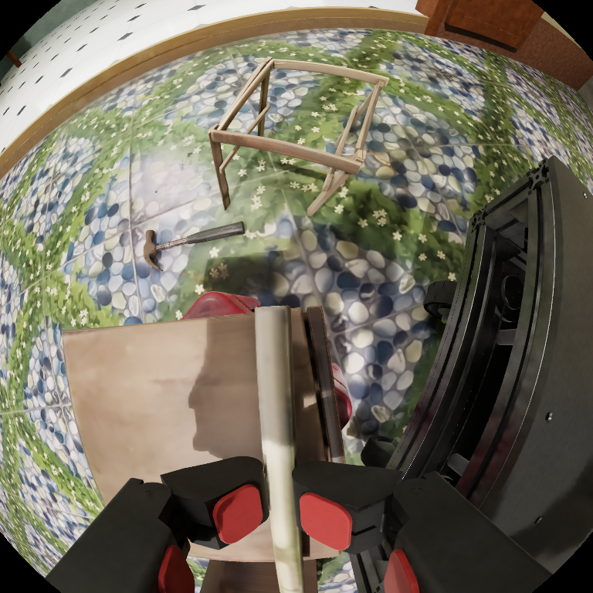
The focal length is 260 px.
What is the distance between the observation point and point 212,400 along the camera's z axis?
16.7cm

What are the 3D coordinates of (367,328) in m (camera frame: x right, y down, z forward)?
(0.151, 0.068, 0.535)

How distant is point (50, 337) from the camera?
532 mm

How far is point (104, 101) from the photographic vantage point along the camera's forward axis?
67.5 cm

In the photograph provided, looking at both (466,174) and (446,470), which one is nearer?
(446,470)

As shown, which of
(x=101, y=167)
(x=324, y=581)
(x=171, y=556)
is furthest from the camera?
(x=101, y=167)

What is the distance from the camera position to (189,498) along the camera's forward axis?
3.44 inches

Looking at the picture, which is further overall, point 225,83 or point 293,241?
point 225,83

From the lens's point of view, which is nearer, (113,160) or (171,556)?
(171,556)

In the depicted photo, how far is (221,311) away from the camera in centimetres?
27.8

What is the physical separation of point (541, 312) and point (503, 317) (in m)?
0.176

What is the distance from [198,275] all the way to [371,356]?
0.418m

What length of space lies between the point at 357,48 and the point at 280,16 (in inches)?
14.15

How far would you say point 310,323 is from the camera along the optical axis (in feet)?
0.588

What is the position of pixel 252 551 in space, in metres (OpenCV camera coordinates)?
(-0.037, 0.219, 0.145)

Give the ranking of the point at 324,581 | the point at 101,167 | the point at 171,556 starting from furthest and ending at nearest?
the point at 101,167 > the point at 324,581 > the point at 171,556

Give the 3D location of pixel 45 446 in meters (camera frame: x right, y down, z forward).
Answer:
(-0.843, 0.505, 0.475)

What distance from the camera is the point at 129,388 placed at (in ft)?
0.549

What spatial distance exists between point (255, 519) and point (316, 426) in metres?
0.077

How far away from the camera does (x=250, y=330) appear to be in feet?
0.572

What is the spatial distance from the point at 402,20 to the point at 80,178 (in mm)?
1574

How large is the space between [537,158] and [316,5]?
1148mm

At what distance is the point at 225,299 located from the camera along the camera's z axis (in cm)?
28.4
